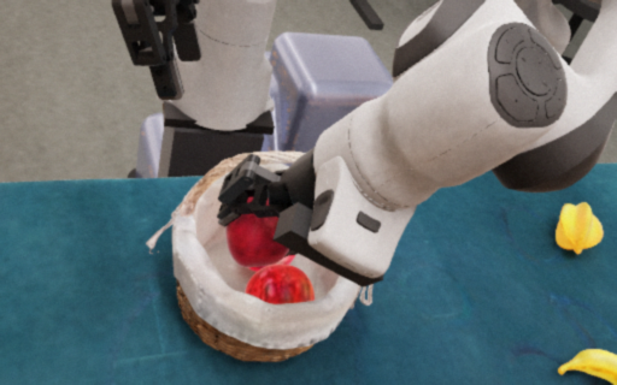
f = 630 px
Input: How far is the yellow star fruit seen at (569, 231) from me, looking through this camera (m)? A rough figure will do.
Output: 0.95 m
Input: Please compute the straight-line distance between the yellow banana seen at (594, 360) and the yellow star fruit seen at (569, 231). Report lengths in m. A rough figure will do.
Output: 0.22 m
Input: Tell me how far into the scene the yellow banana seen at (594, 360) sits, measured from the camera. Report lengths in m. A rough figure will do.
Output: 0.79 m
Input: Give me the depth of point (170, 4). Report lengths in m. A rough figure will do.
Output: 0.50 m
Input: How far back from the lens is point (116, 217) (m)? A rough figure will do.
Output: 0.80 m
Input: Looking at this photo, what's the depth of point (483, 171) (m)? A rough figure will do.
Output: 0.42 m
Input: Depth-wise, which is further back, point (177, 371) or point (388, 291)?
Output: point (388, 291)
